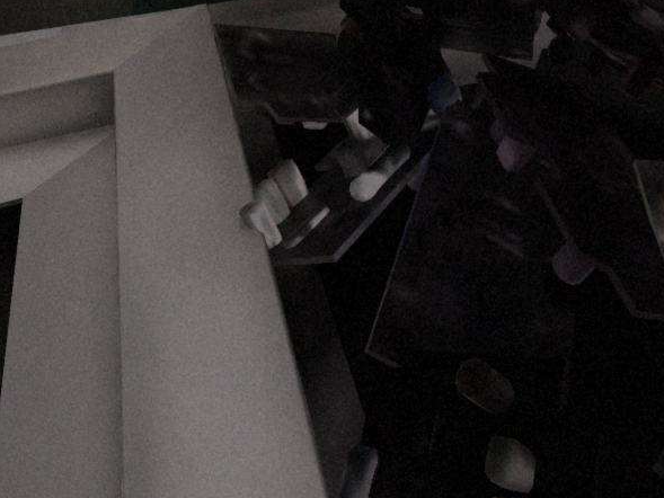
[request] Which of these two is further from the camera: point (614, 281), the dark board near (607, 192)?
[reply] the dark board near (607, 192)
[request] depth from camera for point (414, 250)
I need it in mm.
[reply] 146 millimetres
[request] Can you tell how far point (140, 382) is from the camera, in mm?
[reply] 136 millimetres
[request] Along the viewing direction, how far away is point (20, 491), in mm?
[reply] 143 millimetres
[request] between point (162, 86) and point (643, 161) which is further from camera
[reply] point (162, 86)
